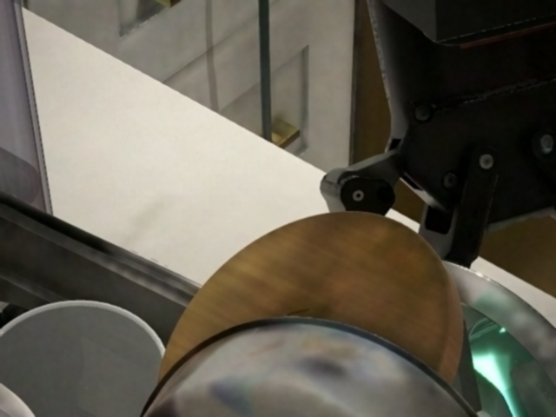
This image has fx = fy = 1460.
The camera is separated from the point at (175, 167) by 72.0 centimeters.
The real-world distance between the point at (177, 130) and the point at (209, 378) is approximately 35.9 centimeters.
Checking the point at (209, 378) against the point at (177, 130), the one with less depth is the point at (209, 378).
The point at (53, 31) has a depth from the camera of 80.2 centimeters.
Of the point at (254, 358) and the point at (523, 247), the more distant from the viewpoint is the point at (523, 247).
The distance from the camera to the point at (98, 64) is 78.0 centimeters.
